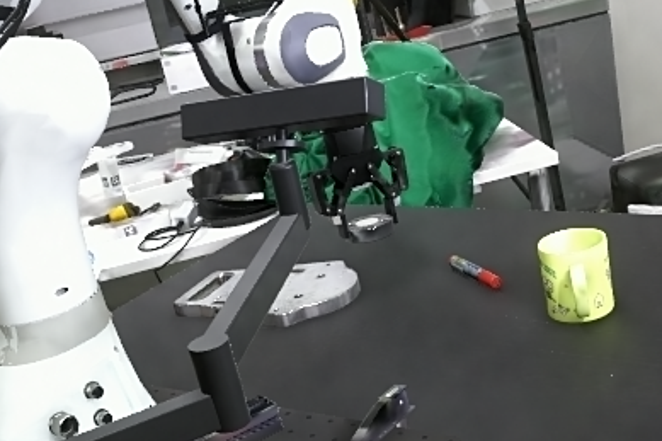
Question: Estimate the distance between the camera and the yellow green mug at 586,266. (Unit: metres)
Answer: Approximately 1.38 m

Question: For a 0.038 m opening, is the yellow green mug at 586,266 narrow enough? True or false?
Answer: False

